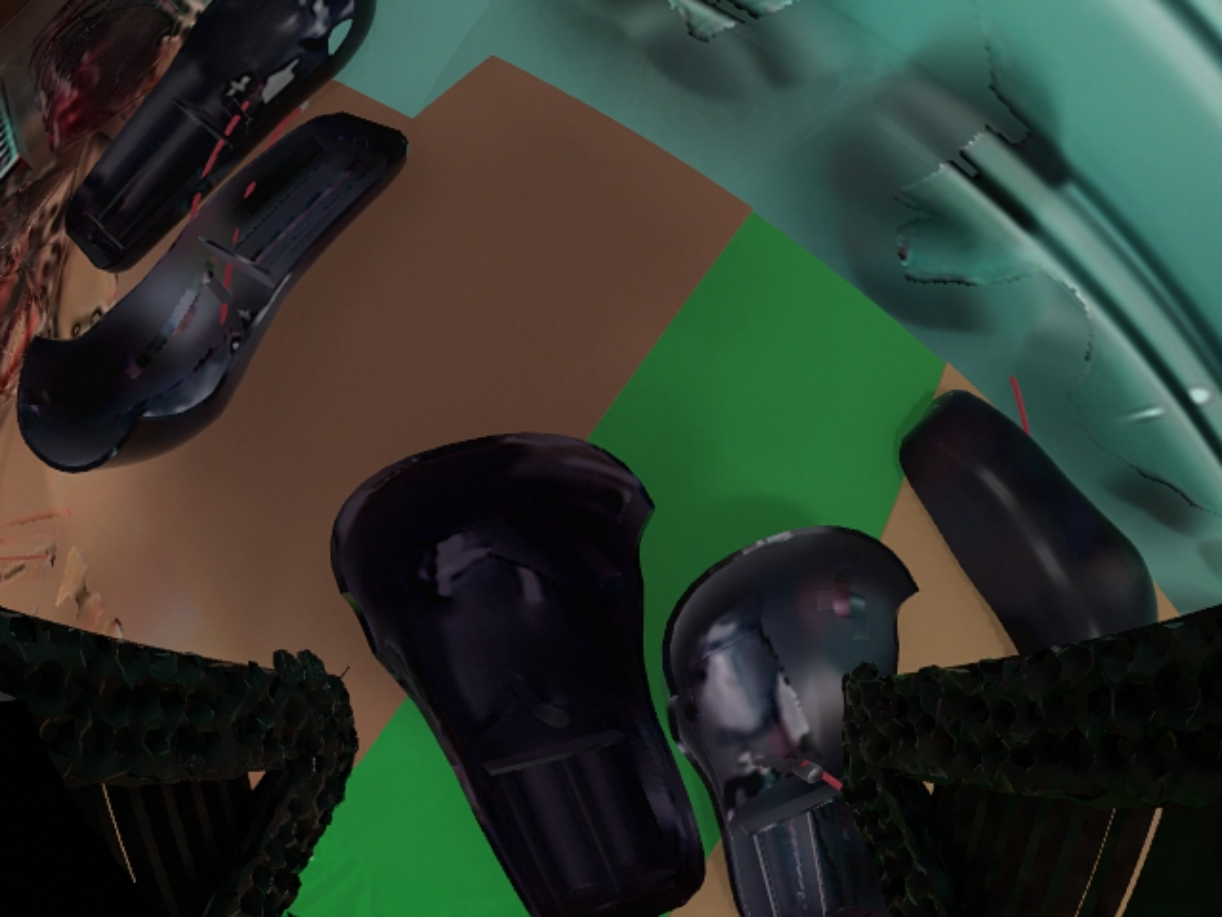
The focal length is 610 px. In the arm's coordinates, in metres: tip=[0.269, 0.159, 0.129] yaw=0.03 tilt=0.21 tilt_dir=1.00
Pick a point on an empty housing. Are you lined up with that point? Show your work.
Empty housing: at (524, 556)
Spot straight below the gripper: (566, 660)
Gap right in the picture ≈ -0.011 m
Gap up in the picture ≈ 0.028 m
Picture right, in the arm's axes = (cos(yaw), sin(yaw)) = (cos(0.03), sin(0.03)) = (1.000, 0.030)
Picture up, in the arm's axes = (-sin(yaw), cos(yaw)) = (-0.030, 1.000)
Move = gap right × picture right + gap up × picture up = -0.011 × (1.000, 0.030) + 0.028 × (-0.030, 1.000) = (-0.012, 0.028) m
Target = tip + move = (0.269, 0.159) + (-0.012, 0.028) = (0.257, 0.187) m
Distance to move = √((-0.012)² + 0.028²) = 0.030 m
Lined up (within 0.02 m)? 0.030 ≥ 0.02, so no
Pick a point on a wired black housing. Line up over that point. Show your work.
Wired black housing: at (203, 96)
Spot straight below the gripper: (566, 660)
Gap right in the picture ≈ -0.147 m
Gap up in the picture ≈ 0.192 m
Picture right, in the arm's axes = (cos(yaw), sin(yaw)) = (cos(0.03), sin(0.03)) = (1.000, 0.030)
Picture up, in the arm's axes = (-sin(yaw), cos(yaw)) = (-0.030, 1.000)
Move = gap right × picture right + gap up × picture up = -0.147 × (1.000, 0.030) + 0.192 × (-0.030, 1.000) = (-0.153, 0.188) m
Target = tip + move = (0.269, 0.159) + (-0.153, 0.188) = (0.116, 0.347) m
Distance to move = √((-0.153)² + 0.188²) = 0.242 m
Lined up already (within 0.02 m)? 0.242 ≥ 0.02, so no
